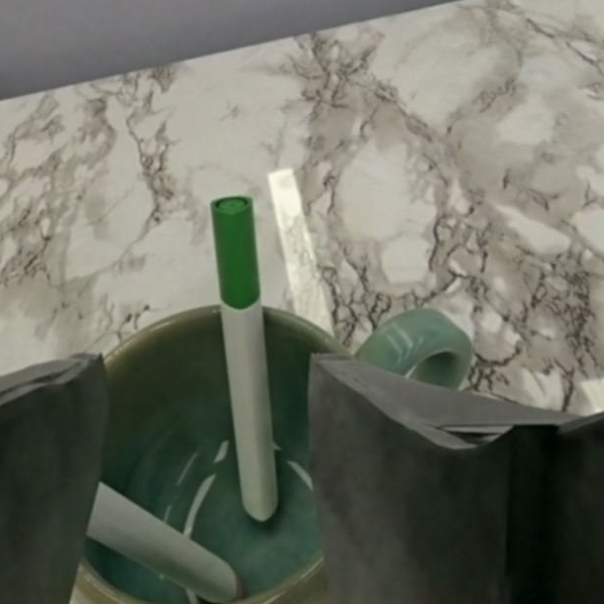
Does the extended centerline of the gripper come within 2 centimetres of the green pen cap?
No
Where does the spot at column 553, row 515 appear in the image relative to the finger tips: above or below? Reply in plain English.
In the image, the spot at column 553, row 515 is below the finger tips.
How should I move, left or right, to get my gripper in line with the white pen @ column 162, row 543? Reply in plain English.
Relative to the gripper, the white pen @ column 162, row 543 is on the left.
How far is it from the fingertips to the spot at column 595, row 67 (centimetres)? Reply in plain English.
Measured from the fingertips, the spot at column 595, row 67 is 39.0 centimetres away.
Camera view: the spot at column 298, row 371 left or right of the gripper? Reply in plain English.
The spot at column 298, row 371 is positioned to the gripper's right.
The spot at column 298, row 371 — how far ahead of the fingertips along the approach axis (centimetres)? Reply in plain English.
The along-axis distance from the fingertips to the spot at column 298, row 371 works out to 8.4 centimetres.
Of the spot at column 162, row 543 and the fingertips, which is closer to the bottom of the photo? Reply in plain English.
The spot at column 162, row 543 is closer to the bottom edge than the fingertips.
